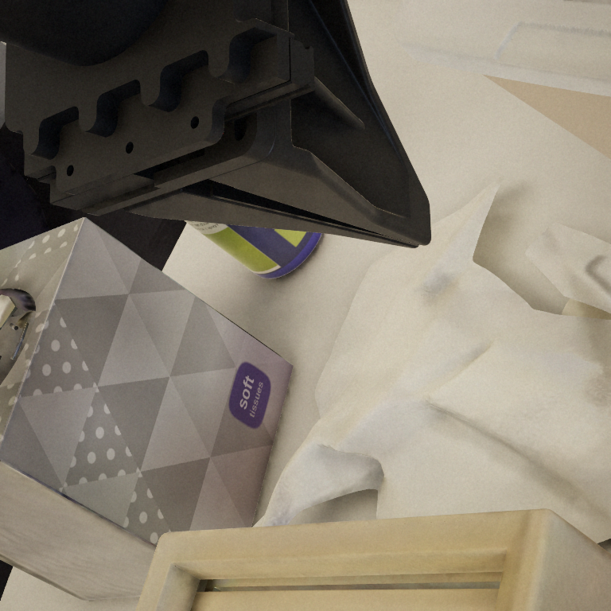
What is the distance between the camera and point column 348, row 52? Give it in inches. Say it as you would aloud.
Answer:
thirteen inches
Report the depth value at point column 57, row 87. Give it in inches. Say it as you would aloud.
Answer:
twelve inches
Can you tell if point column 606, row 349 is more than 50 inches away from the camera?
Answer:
no
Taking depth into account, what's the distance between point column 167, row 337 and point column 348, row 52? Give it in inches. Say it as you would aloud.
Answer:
eleven inches
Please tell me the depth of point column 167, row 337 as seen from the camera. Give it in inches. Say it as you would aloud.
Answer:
twenty-three inches
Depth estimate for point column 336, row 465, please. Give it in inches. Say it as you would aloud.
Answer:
twenty-two inches
